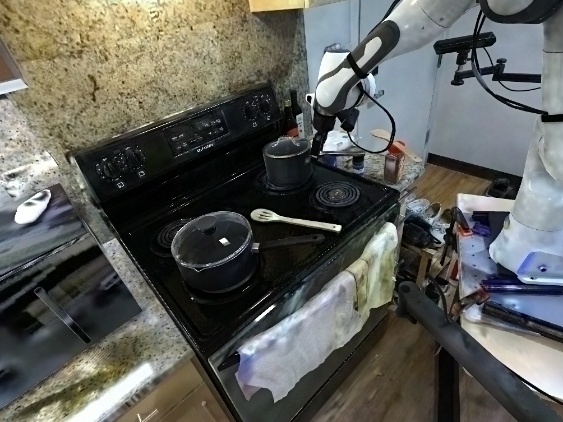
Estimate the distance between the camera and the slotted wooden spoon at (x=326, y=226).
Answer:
35.4 inches
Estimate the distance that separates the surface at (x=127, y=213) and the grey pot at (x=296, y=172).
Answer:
23.5 inches
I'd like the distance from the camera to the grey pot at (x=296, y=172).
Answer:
41.6 inches
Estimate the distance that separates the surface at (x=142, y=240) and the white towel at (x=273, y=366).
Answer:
22.3 inches
